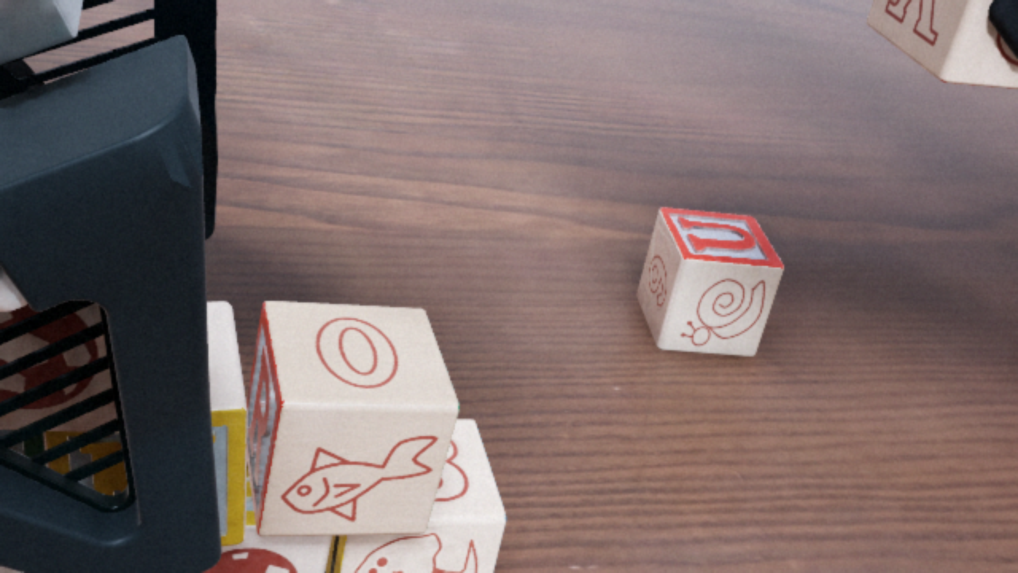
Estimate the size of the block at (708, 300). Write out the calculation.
Real span ≈ 4.1 cm
Opposite edges: (703, 353), (717, 213)
Span in the image = √((717 − 703)² + (353 − 213)²) = 141 px
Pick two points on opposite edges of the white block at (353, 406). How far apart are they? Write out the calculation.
Real span ≈ 4.0 cm
Opposite edges: (353, 305), (353, 534)
Span in the image = 534 − 305 = 229 px
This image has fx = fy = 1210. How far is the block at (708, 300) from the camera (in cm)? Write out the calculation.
Distance = focal length × real span / span in the image = 1210 × 4.1 / 141 = 35.2 cm
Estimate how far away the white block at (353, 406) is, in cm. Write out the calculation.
Distance = focal length × real span / span in the image = 1210 × 4.0 / 229 = 21.1 cm
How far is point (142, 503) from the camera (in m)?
0.153
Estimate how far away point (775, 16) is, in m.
0.625
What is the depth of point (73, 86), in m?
0.121
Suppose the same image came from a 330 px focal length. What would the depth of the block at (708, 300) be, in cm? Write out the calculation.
Distance = focal length × real span / span in the image = 330 × 4.1 / 141 = 9.6 cm
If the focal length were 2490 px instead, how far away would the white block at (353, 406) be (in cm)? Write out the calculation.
Distance = focal length × real span / span in the image = 2490 × 4.0 / 229 = 43.5 cm
